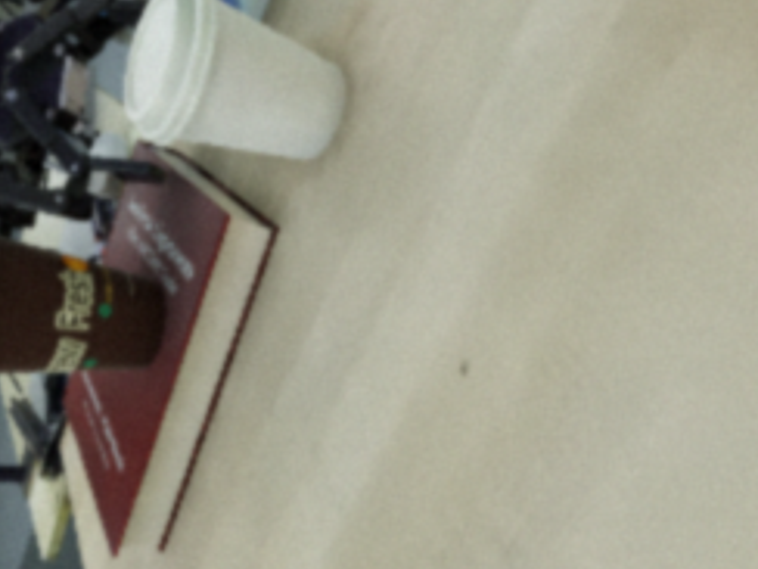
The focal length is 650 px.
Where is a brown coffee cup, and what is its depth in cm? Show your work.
Position in the image: (23, 318)
Endpoints: (60, 252), (60, 372)
Size in pixels = 372 - 252 = 120 px
Real size ~ 7.1 cm
Depth = focal length * real size / size in pixels = 650 * 7.1 / 120 = 38.5 cm
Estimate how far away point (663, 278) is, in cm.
19.6
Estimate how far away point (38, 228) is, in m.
1.481
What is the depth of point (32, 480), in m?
1.139
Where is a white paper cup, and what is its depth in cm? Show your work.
Position in the image: (299, 101)
Endpoints: (252, 152), (286, 37)
Size in pixels = sqrt((286 - 252)**2 + (152 - 37)**2) = 120 px
Real size ~ 6.0 cm
Depth = focal length * real size / size in pixels = 650 * 6.0 / 120 = 32.5 cm
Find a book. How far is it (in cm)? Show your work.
Position in the image: (150, 467)
Endpoints: (106, 540), (210, 174)
Size in pixels = sqrt((210 - 106)**2 + (540 - 174)**2) = 380 px
Real size ~ 25.9 cm
Depth = focal length * real size / size in pixels = 650 * 25.9 / 380 = 44.3 cm
